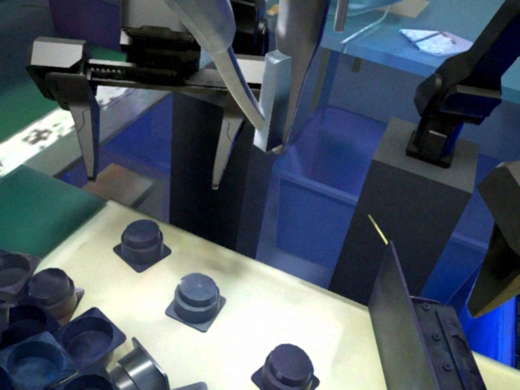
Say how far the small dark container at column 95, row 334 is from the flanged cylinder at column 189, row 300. The distance from the small dark container at column 95, row 334 to the flanged cylinder at column 189, row 300 is 3.2 inches.
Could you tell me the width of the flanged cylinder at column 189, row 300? The physical width of the flanged cylinder at column 189, row 300 comes out to 1.8 inches.
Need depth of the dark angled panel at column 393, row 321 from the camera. The range from the camera to the dark angled panel at column 393, row 321 is 16.4 inches.
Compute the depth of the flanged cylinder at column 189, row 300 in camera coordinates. In camera coordinates, the flanged cylinder at column 189, row 300 has a depth of 17.1 inches.
